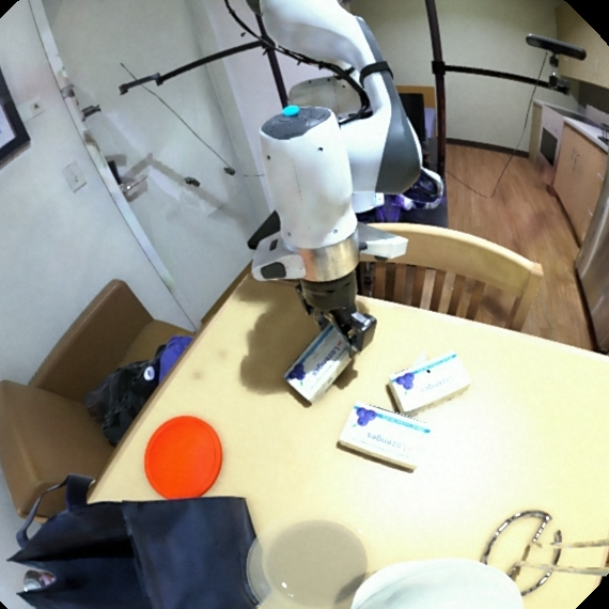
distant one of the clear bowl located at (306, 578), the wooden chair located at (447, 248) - the wooden chair
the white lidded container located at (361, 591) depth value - 18 centimeters
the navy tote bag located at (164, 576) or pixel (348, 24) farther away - pixel (348, 24)
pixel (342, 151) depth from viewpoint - 24 centimeters
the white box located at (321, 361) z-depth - 44 centimeters
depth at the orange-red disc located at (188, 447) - 41 centimeters
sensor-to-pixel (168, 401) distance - 49 centimeters
